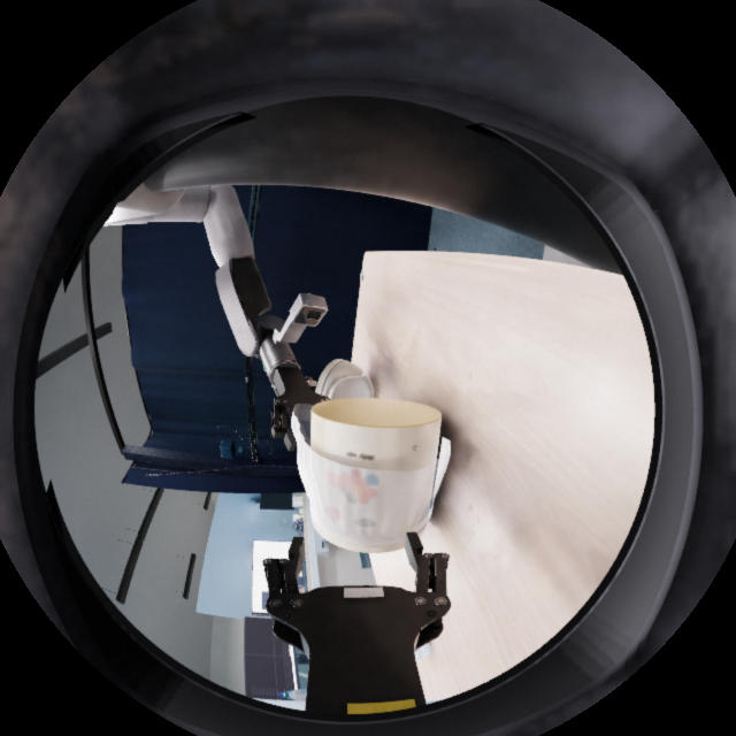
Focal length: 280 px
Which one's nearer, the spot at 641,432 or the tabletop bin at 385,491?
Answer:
the spot at 641,432
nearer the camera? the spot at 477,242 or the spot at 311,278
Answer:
the spot at 477,242
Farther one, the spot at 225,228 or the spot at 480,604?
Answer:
the spot at 225,228
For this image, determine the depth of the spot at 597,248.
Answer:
0.221 meters
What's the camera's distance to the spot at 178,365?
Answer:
1.560 meters
